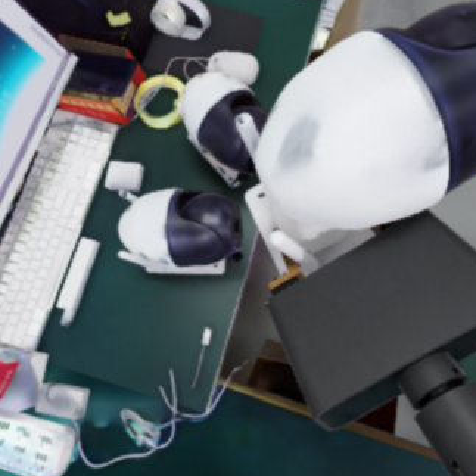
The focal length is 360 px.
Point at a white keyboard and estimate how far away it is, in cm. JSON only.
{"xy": [53, 238], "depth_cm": 67.8}
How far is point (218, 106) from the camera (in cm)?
51.0
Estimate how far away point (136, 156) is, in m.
0.719
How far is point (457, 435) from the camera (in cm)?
18.0
